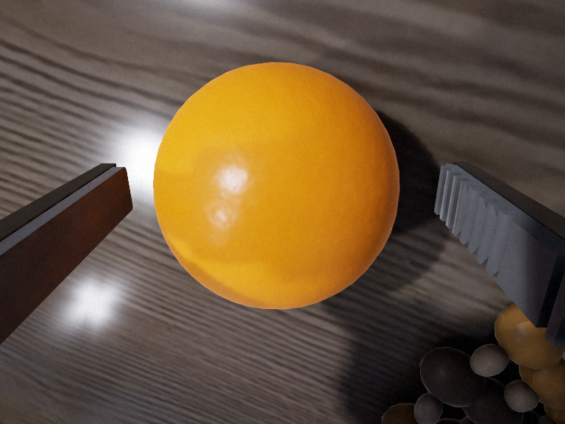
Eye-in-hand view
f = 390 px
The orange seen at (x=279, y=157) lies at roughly 6.7 cm from the camera.
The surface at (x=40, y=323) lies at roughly 17.1 cm from the camera.
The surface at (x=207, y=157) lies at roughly 7.0 cm from the camera.
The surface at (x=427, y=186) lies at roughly 11.6 cm from the camera.
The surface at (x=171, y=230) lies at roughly 7.8 cm from the camera.
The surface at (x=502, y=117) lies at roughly 10.6 cm from the camera.
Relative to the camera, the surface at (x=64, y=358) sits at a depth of 17.4 cm.
